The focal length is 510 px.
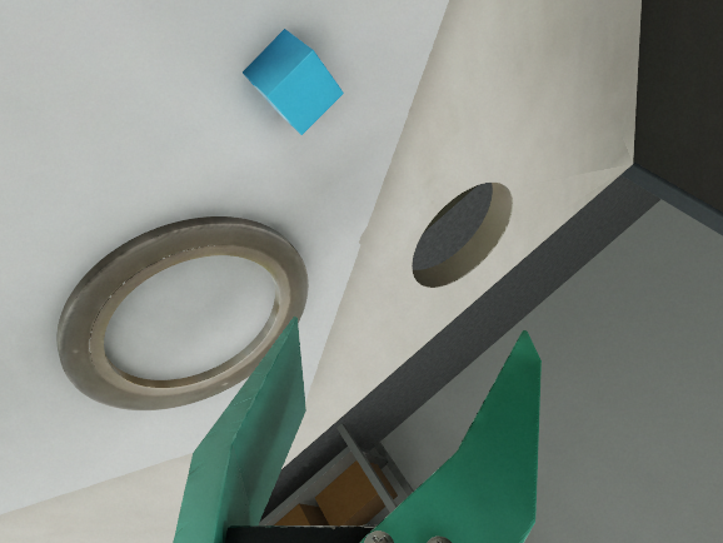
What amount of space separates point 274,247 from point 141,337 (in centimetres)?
6.8

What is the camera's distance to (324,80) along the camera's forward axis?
6.42 inches

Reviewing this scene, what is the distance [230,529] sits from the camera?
91 millimetres

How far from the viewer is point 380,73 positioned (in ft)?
0.650

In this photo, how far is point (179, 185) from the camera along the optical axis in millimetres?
181

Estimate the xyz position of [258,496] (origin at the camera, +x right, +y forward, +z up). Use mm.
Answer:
(-25, 121, -53)

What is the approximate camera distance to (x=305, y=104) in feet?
0.541

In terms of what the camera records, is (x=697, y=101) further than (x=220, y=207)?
Yes

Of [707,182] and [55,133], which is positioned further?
[707,182]

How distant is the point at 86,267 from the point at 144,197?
1.32 inches

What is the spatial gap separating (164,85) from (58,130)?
0.033 metres

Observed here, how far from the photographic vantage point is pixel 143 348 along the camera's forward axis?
220mm

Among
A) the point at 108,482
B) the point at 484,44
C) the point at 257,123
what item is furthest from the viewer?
the point at 108,482

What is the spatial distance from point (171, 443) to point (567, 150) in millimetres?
290

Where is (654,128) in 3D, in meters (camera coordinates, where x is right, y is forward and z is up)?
(0.190, 0.339, 0.093)

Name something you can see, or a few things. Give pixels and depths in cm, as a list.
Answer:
- blue cube [287, 63]: 15.8 cm

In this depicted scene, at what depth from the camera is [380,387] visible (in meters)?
2.081

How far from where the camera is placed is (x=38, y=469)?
23.1 cm
